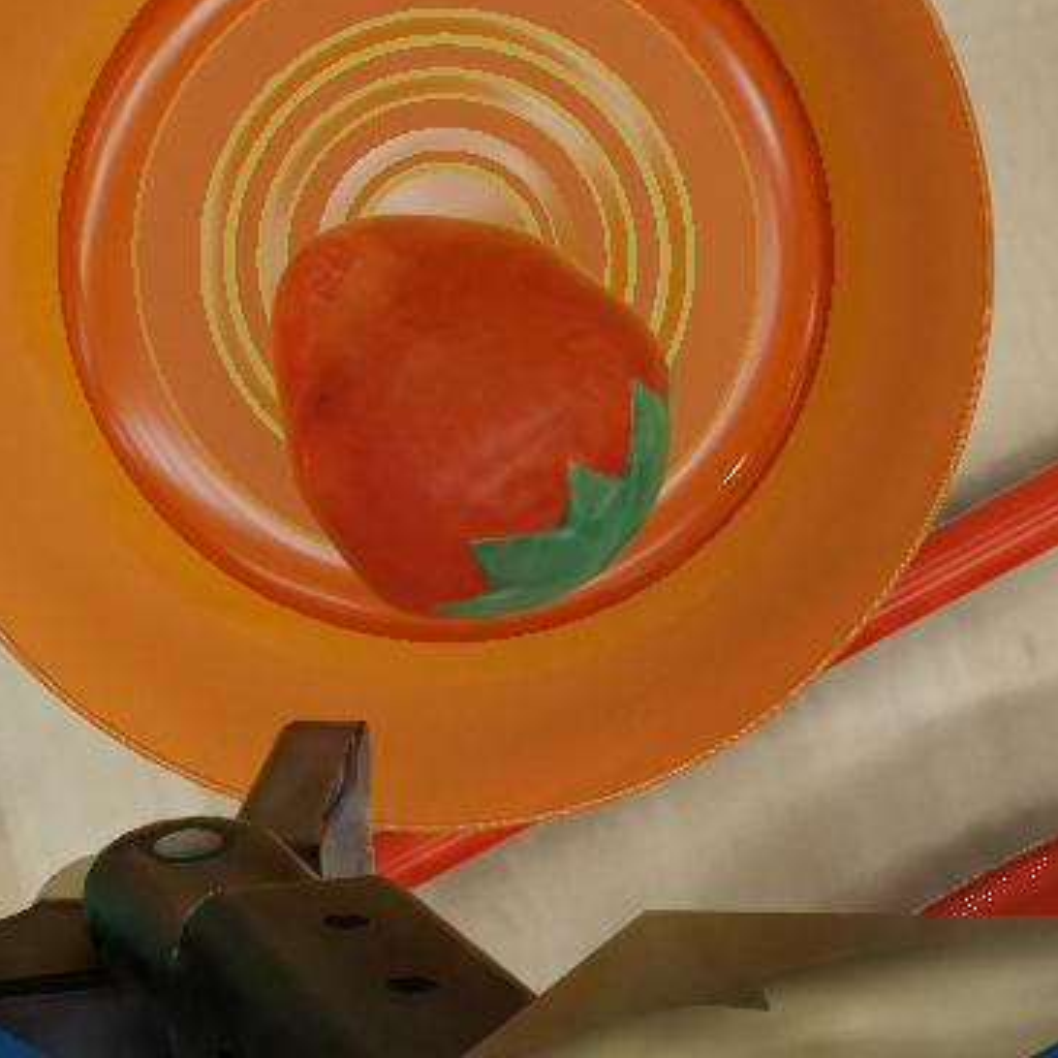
Question: What's the distance to the red toy at pixel (550,443) from the camera position? Report lengths in millimetres. Answer in JSON.
Answer: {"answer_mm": 235}

Question: In this image, is the red toy at pixel (550,443) narrower than 30 mm? Answer in JSON.
Answer: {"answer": false}

